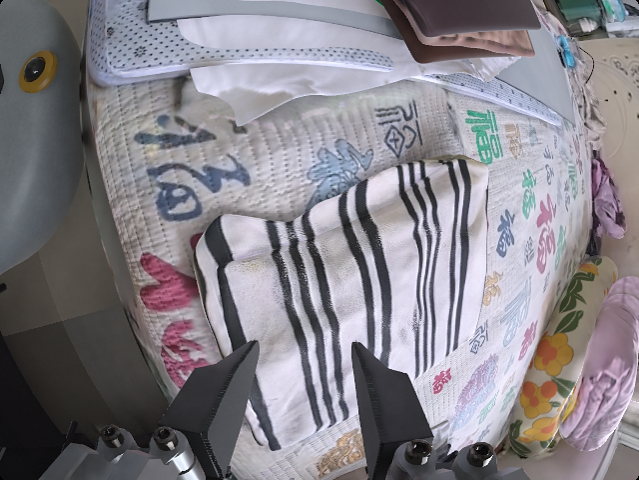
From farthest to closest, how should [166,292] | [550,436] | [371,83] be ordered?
1. [550,436]
2. [371,83]
3. [166,292]

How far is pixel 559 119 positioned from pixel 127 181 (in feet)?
3.426

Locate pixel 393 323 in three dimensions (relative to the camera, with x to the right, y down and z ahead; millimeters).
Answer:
(70, 79, 244)

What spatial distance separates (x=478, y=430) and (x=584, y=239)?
102.2 centimetres

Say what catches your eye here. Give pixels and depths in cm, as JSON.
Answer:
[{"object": "grey board", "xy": [199, 10], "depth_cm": 14.3}, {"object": "purple crumpled cloth", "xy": [600, 177], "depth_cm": 87.1}, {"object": "white dotted mat", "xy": [134, 51], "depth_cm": 13.4}, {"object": "pink folded quilt", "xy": [622, 305], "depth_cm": 52.9}, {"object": "white crumpled sheet", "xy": [284, 82], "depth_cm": 19.0}]

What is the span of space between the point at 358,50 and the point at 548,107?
2.172ft

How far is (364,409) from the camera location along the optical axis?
0.068 meters

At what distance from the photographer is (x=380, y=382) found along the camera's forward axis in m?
0.069

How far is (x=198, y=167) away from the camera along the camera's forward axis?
174 mm

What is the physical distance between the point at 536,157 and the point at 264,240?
1.901 ft

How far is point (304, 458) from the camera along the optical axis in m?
0.255

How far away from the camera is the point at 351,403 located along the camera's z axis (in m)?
0.242

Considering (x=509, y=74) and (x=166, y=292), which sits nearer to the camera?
(x=166, y=292)

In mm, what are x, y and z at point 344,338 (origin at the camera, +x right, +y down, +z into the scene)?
(22, 84, 222)

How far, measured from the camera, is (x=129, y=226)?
172mm

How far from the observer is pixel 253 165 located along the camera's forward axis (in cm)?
19.2

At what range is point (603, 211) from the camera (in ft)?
2.830

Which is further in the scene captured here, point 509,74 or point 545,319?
point 545,319
